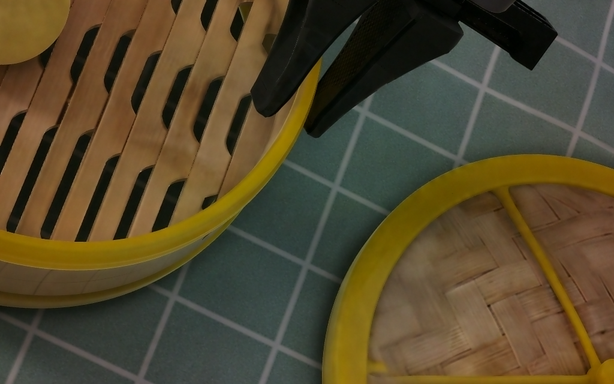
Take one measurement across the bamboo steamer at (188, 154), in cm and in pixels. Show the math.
Actual span: about 11.0 cm
Opposite edges: (9, 154), (288, 154)
Apparent span = 288 - 9 = 279 px
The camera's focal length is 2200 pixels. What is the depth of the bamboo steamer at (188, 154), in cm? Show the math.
Distance = focal length * actual span / apparent span = 2200 * 11.0 / 279 = 86.7 cm
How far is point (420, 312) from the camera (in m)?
0.911
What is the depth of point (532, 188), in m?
0.958
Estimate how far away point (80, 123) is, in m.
0.878
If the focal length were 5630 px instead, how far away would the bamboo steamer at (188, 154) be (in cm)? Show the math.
Distance = focal length * actual span / apparent span = 5630 * 11.0 / 279 = 222.0 cm
